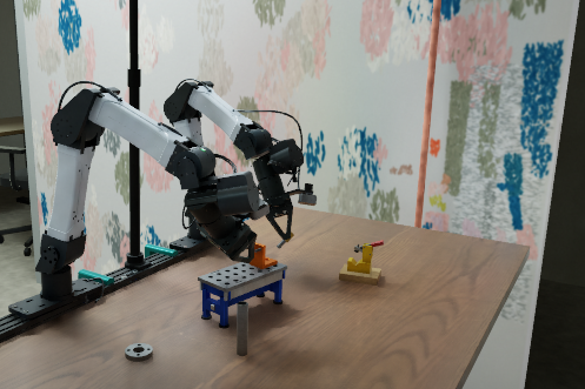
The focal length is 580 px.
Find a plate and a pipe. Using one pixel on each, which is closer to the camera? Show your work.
Plate: at (228, 274), depth ≈ 119.6 cm
Pipe: at (243, 310), depth ≈ 102.4 cm
Comparison: 102.4 < 119.6
Answer: pipe
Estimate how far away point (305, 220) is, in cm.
189.6
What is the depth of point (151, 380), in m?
0.971
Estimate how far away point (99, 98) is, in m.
1.053
